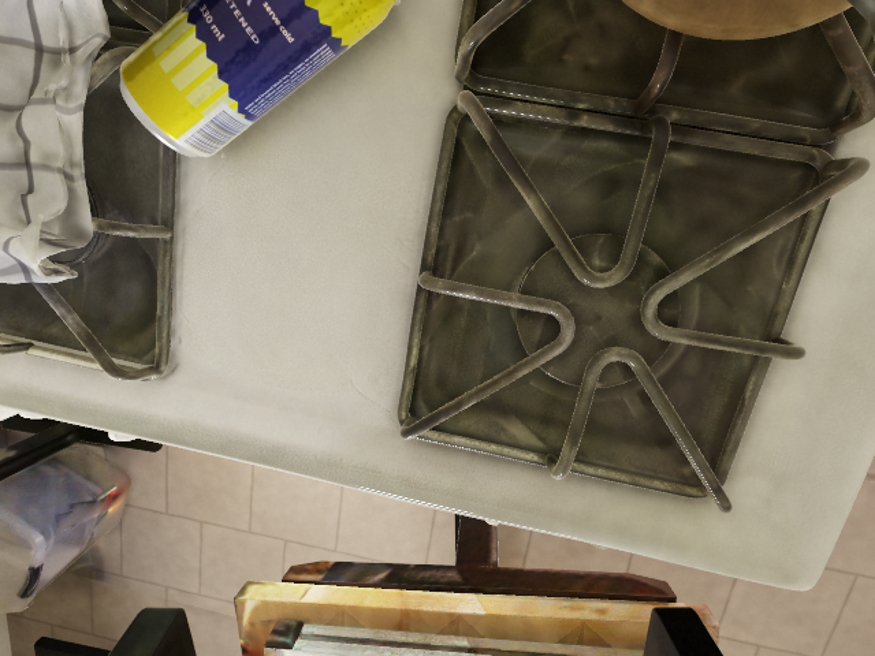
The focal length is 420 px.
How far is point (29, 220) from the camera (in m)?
0.245
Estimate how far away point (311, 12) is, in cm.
20.3
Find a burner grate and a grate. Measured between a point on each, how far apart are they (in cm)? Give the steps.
Burner grate: pixel (844, 172), depth ≈ 20.4 cm
Grate: pixel (848, 53), depth ≈ 19.4 cm
Gap in the image plane ≈ 5.2 cm
Depth gap = 20.4 − 19.4 = 1.0 cm
Total distance = √(gap in the image plane² + depth gap²) = √(5.2² + 1.0²) = 5.3 cm
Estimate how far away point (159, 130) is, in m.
0.223
